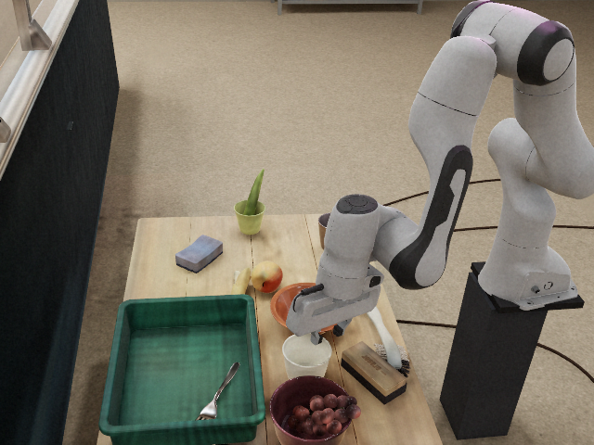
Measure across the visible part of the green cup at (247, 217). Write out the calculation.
Actual size ≈ 6.5 cm
Opposite edges: (236, 217), (262, 217)
Size in pixels = 262 − 236 = 26 px
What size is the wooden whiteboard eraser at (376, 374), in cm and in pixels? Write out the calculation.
Actual size ≈ 13.2 cm
Opposite edges: (347, 348), (399, 395)
Size in pixels = √((399 − 347)² + (395 − 348)²) = 70 px
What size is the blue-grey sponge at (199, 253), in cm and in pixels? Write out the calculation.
Actual size ≈ 11.6 cm
Opposite edges: (181, 267), (218, 240)
Size in pixels = √((218 − 181)² + (267 − 240)²) = 46 px
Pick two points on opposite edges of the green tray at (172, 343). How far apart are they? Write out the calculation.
Actual size ≈ 27.2 cm
Opposite edges: (106, 374), (260, 367)
Size in pixels = √((260 − 106)² + (374 − 367)²) = 154 px
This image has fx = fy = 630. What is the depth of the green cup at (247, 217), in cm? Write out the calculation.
Distance = focal length × actual size ÷ size in pixels = 630 × 6.5 ÷ 26 = 157.5 cm
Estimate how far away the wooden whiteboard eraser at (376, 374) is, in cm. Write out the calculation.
Distance = focal length × actual size ÷ size in pixels = 630 × 13.2 ÷ 70 = 118.8 cm
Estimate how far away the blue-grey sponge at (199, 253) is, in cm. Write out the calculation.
Distance = focal length × actual size ÷ size in pixels = 630 × 11.6 ÷ 46 = 158.9 cm
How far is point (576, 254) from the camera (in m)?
2.429
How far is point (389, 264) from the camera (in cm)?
109.3
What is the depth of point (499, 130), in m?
1.340
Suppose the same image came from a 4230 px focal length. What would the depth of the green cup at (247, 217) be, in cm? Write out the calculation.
Distance = focal length × actual size ÷ size in pixels = 4230 × 6.5 ÷ 26 = 1057.5 cm
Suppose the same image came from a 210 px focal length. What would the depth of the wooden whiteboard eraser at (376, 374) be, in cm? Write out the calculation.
Distance = focal length × actual size ÷ size in pixels = 210 × 13.2 ÷ 70 = 39.6 cm
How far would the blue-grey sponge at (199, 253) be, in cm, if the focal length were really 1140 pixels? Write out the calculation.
Distance = focal length × actual size ÷ size in pixels = 1140 × 11.6 ÷ 46 = 287.5 cm
